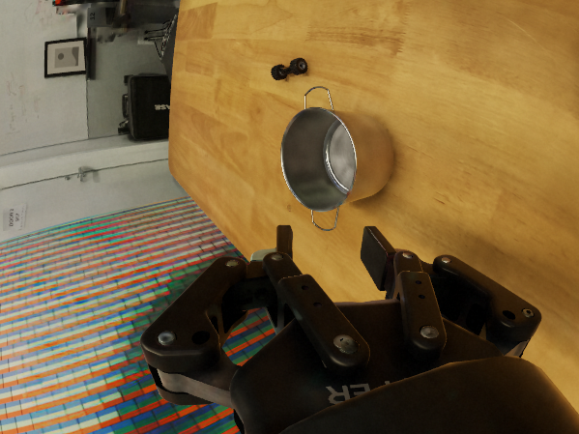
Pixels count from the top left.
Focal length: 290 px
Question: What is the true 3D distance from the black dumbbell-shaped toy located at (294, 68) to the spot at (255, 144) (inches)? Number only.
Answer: 6.0

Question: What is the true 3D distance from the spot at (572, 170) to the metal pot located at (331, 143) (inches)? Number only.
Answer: 9.8

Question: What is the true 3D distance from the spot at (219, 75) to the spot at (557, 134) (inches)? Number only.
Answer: 19.9

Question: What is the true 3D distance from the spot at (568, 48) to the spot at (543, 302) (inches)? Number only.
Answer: 7.9

